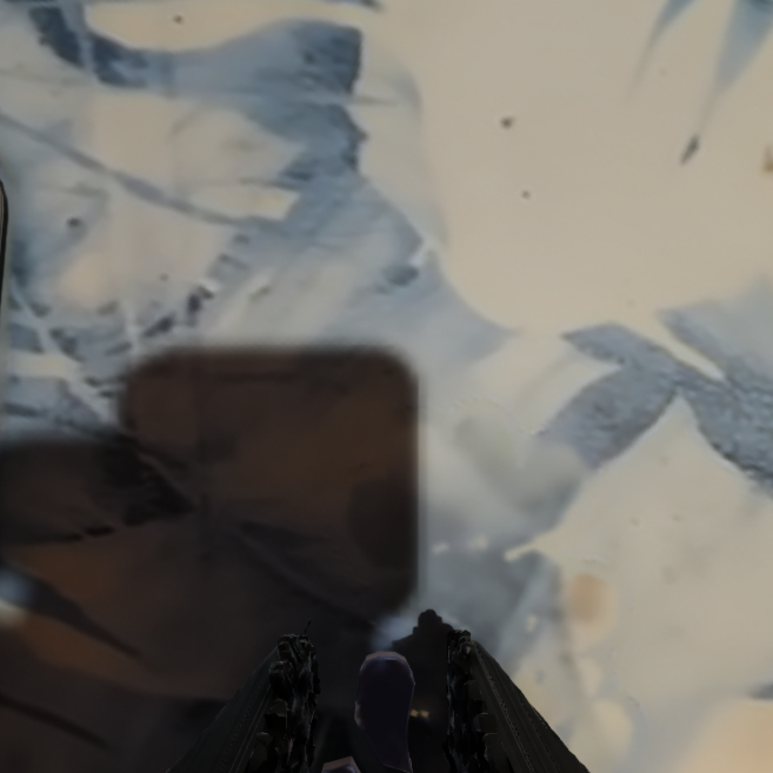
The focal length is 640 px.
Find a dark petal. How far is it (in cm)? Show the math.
Position in the image: (375, 682)
Edges: (383, 763), (386, 651)
Size in pixels = sqrt((386 - 383)^2 + (763 - 651)^2) = 112 px
Physical size ≈ 1.8 cm
Distance from the camera = focal length * physical size / size in pixels = 640 * 1.8 / 112 = 10.3 cm
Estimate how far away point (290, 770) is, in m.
0.08
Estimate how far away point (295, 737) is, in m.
0.08
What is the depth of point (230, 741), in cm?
6.5
